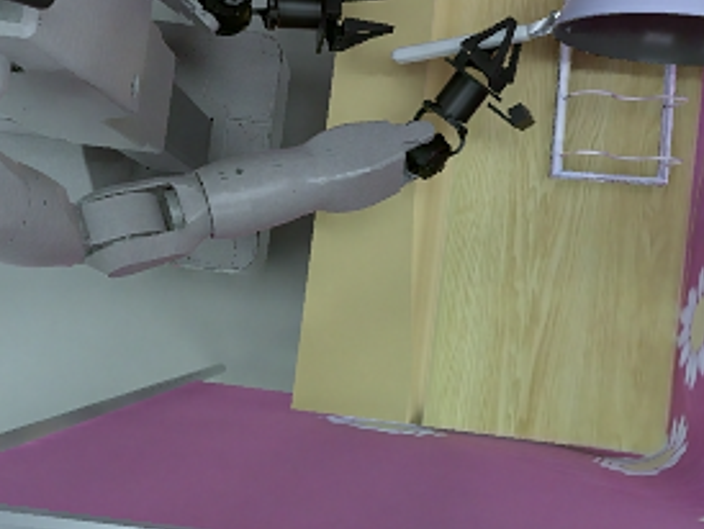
depth diff the point at <217, 62> - the wire rack at pixel <664, 129> - 2 ft
the point at <340, 101> camera range - 6 ft
closer to camera (the point at <404, 247> vs the point at <11, 224>) - The point at <11, 224>
estimated depth of the point at <301, 55> - 9 ft
the point at <222, 371> vs the point at <656, 39> nearer - The point at <656, 39>
3D dist the wire rack at pixel <664, 129> to the point at <222, 371> - 4 ft
distance the point at <656, 39> to the point at <301, 55> - 4 ft
